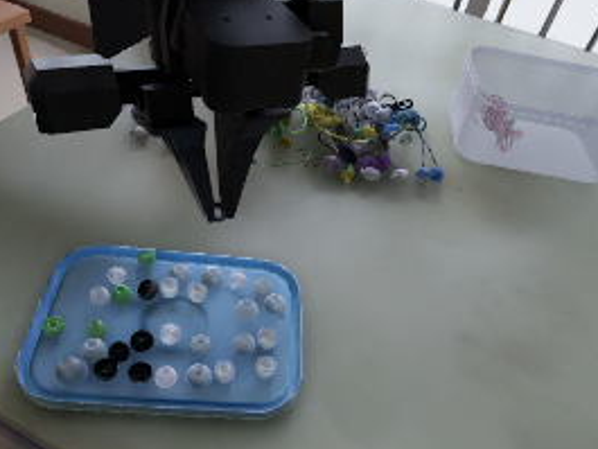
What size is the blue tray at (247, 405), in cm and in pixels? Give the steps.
Actual span: about 17.2 cm
Edges: (29, 324), (302, 339)
Span in pixels = sqrt((302 - 29)^2 + (339 - 324)^2) = 273 px
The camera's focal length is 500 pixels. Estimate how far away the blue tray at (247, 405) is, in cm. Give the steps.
Depth = focal length * actual span / span in pixels = 500 * 17.2 / 273 = 31.5 cm
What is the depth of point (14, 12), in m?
1.253
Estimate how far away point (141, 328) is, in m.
0.317
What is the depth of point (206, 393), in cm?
29.3
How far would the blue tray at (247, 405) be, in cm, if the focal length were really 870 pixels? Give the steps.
Depth = focal length * actual span / span in pixels = 870 * 17.2 / 273 = 54.8 cm
